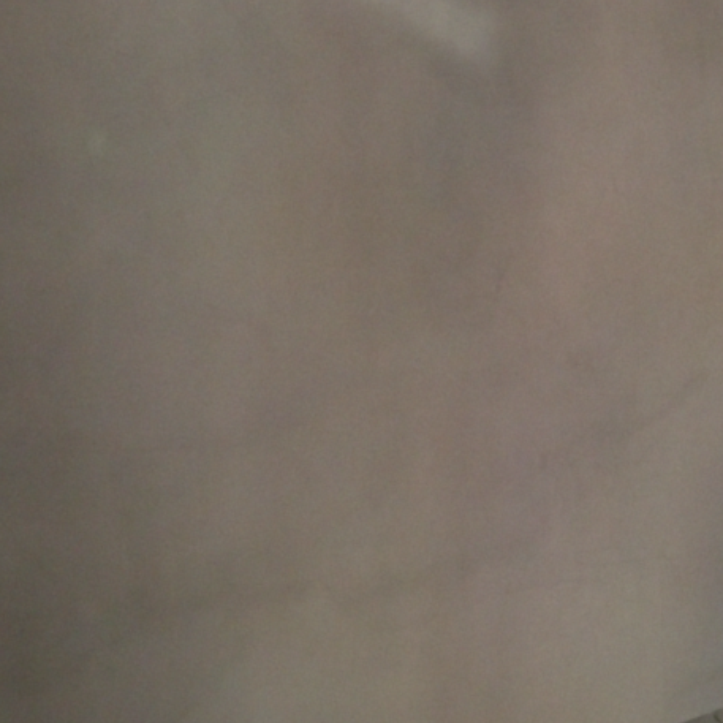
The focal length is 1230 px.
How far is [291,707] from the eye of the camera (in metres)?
0.342

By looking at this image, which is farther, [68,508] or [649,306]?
[649,306]

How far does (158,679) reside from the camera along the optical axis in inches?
12.24

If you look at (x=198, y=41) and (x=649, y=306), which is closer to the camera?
(x=198, y=41)

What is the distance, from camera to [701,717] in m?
0.175

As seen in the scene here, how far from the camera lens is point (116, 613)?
0.299 metres

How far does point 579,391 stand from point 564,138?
8.4 cm

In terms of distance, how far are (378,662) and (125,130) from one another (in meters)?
0.172

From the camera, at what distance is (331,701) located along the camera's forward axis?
1.155 feet

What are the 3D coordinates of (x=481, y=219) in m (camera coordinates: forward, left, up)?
(0.362, -0.036, 0.042)

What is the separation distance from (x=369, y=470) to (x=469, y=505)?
0.045 meters

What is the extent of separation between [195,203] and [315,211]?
0.122 feet

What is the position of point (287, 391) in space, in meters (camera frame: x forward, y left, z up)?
(0.323, 0.019, -0.008)

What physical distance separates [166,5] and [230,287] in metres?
0.069

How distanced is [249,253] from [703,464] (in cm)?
23.2

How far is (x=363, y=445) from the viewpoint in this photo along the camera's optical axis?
1.130 ft

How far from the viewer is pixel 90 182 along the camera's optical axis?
10.86 inches

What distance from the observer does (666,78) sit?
0.412 meters

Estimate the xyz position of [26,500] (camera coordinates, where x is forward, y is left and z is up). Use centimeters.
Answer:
(27.9, 7.4, -3.1)

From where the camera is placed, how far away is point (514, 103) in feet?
1.192
